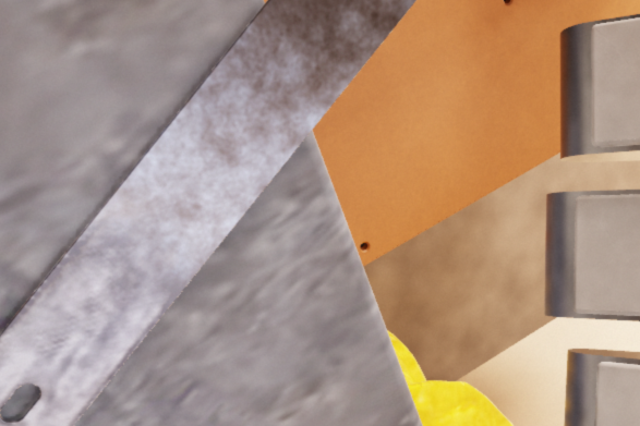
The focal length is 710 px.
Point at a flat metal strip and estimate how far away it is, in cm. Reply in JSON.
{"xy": [136, 278], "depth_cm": 16.3}
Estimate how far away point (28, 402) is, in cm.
16.4
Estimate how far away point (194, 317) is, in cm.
17.5
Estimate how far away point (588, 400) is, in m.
0.156
